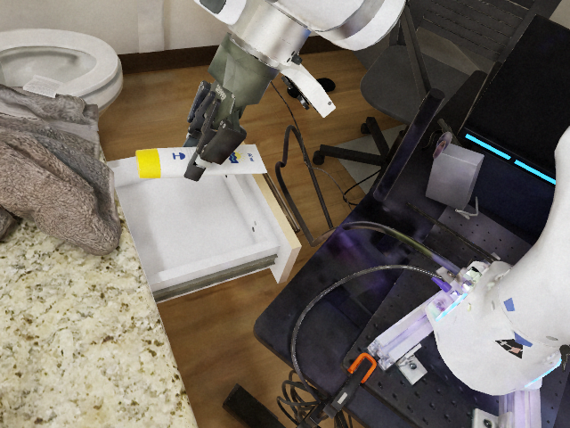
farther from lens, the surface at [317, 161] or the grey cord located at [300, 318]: the surface at [317, 161]
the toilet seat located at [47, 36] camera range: 57.1 inches
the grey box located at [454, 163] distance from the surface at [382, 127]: 53.9 inches
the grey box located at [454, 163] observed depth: 34.0 inches
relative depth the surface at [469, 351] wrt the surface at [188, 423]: 5.3 inches
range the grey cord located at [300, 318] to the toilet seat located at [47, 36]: 50.5 inches
